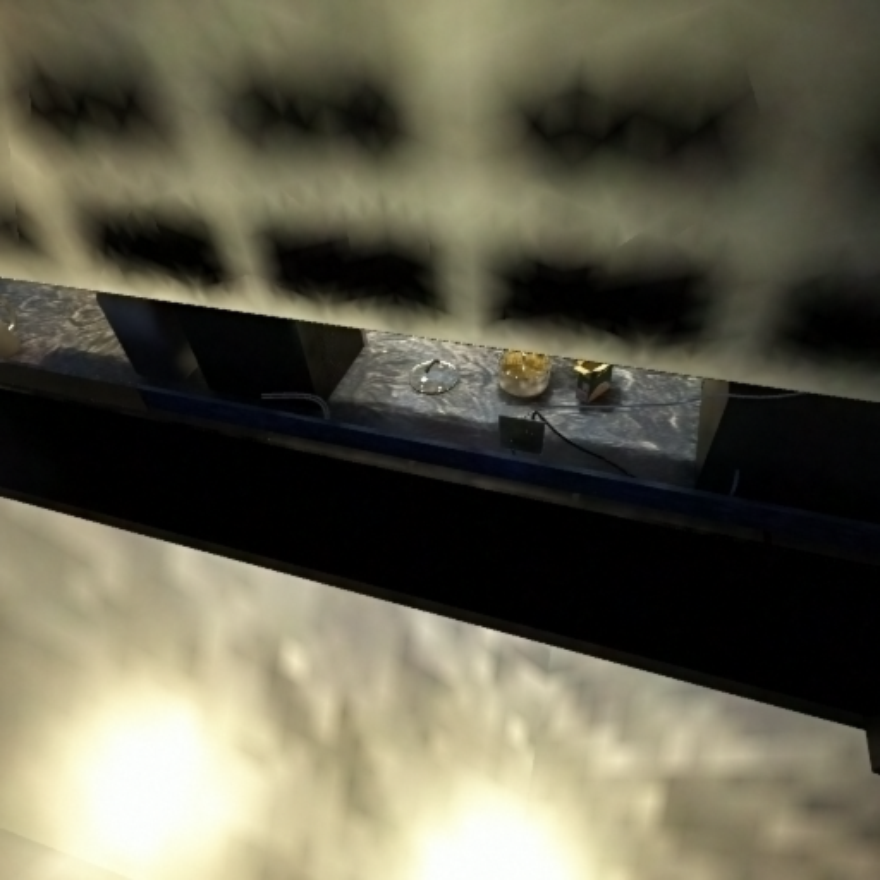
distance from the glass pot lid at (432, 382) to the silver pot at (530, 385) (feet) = 1
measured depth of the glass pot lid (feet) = 6
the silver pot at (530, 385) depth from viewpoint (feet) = 6
